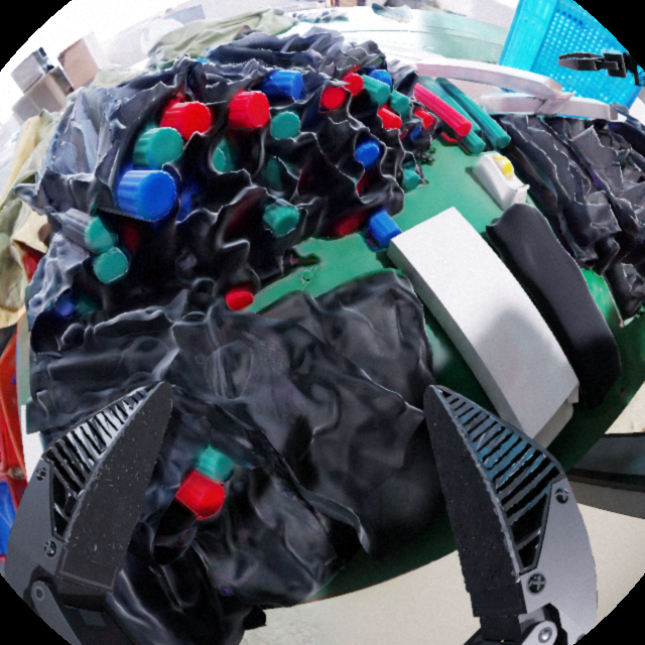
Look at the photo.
viewer distance to the small bag at x=619, y=275 = 323 mm
pixel x=142, y=353 range from camera = 273 mm
the crumpled black bag at x=342, y=405 distance to camera = 228 mm
the long white box at x=460, y=276 z distance from camera = 327 mm
camera range gap pixel x=577, y=343 over pixel x=318, y=380 = 64 mm
